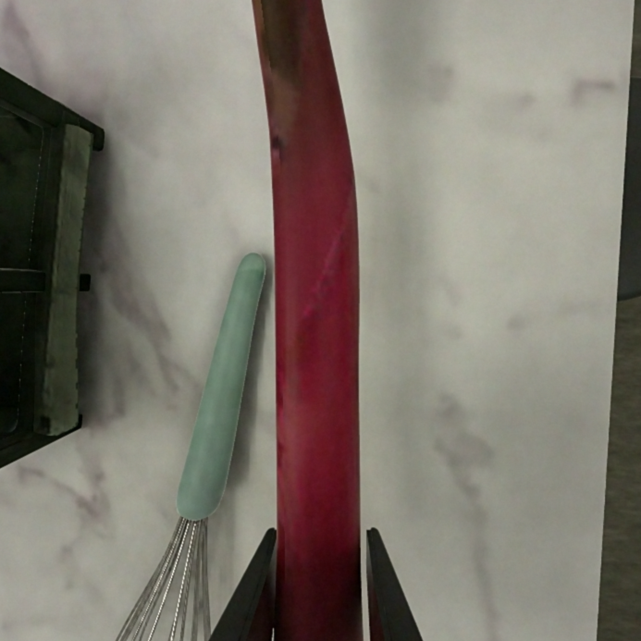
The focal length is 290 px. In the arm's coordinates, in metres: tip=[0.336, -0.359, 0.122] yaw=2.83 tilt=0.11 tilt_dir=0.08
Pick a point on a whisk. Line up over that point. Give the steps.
Whisk: at (219, 388)
Spot straight below the gripper: (348, 415)
Error right in the picture: about -0.060 m
Error up in the picture: about 0.021 m
Picture right, in the arm's axes = (cos(yaw), sin(yaw)) = (cos(2.83), sin(2.83)) = (-0.952, 0.307)
Picture up, in the arm's axes = (-sin(yaw), cos(yaw)) = (-0.307, -0.952)
Move = error right * picture right + error up * picture up = -0.060 * (-0.952, 0.307) + 0.021 * (-0.307, -0.952) = (0.051, -0.038) m
Goal = tip + move = (0.336, -0.359) + (0.051, -0.038) = (0.387, -0.397) m
Distance to move = sqrt(0.051^2 + (-0.038)^2) = 0.064 m
Lined up before moving (within 0.02 m)? 0.064 >= 0.02, so no
